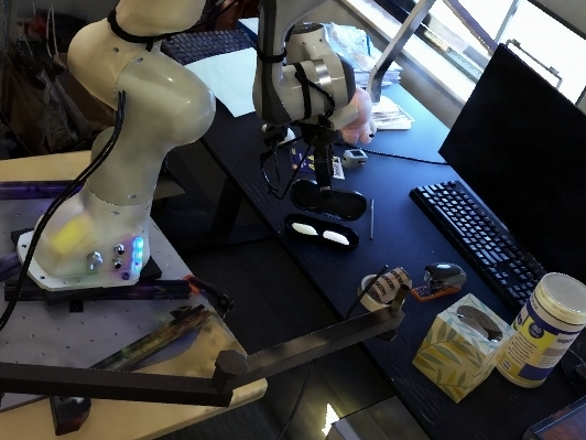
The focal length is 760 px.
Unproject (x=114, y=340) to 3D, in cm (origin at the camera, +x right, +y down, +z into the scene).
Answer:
(-28.7, 19.3, 121.4)

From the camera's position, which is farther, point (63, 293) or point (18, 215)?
point (18, 215)

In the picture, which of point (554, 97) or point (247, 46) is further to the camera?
point (247, 46)

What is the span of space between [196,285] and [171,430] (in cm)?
29.2

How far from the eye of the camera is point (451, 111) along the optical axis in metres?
2.388

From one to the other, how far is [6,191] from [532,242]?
1092 mm

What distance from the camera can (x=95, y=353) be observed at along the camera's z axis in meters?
1.183

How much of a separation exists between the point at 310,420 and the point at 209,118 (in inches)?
51.74

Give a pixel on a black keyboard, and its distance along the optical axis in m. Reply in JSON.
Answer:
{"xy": [503, 263], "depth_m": 1.717}

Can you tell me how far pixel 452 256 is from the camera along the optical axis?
173.6 centimetres

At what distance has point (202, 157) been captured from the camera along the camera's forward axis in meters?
3.063

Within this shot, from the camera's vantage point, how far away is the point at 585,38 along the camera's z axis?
2.045 m

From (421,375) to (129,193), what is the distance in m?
0.633

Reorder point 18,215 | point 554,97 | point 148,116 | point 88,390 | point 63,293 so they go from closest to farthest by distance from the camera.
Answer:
point 88,390, point 148,116, point 63,293, point 18,215, point 554,97

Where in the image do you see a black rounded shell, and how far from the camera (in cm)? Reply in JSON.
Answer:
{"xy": [350, 208], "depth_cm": 167.6}

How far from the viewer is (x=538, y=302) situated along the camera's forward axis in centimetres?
137.8

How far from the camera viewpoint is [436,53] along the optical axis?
2.544 meters

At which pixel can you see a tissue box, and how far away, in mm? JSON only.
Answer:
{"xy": [460, 349], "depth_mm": 1336}

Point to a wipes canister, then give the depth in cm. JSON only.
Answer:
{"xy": [555, 294], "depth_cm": 136.4}

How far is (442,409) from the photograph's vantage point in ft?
4.451

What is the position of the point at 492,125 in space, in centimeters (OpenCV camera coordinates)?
(46.0, -21.8, 175.0)
